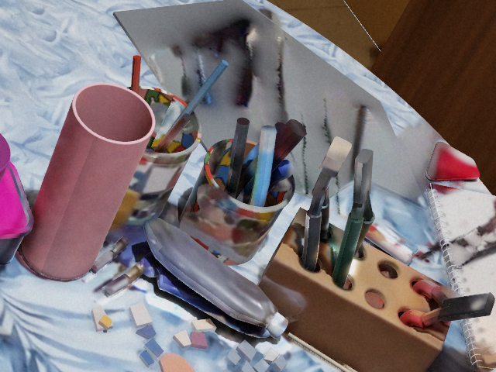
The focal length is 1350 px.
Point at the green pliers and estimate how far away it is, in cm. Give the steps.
Pixel: (353, 238)
Edge pixels: (348, 217), (373, 222)
Size in pixels = √((373 − 348)² + (222 − 217)²) = 25 px
Actual size ≈ 2.4 cm
Depth = focal length × actual size / size in pixels = 1350 × 2.4 / 25 = 129.6 cm
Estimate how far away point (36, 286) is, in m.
1.241
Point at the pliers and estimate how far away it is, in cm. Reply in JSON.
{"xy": [319, 218], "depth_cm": 123.9}
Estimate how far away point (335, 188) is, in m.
1.478
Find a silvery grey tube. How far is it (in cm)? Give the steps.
Pixel: (235, 304)
Edge pixels: (143, 227), (271, 321)
Size in pixels = √((271 − 143)² + (321 − 227)²) = 159 px
Actual size ≈ 15.1 cm
Depth = focal length × actual size / size in pixels = 1350 × 15.1 / 159 = 128.2 cm
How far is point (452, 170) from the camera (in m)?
1.569
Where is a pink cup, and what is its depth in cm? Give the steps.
Pixel: (68, 247)
Edge pixels: (48, 167), (124, 196)
Size in pixels = √((124 − 48)² + (196 − 167)²) = 81 px
Actual size ≈ 7.2 cm
Depth = focal length × actual size / size in pixels = 1350 × 7.2 / 81 = 120.0 cm
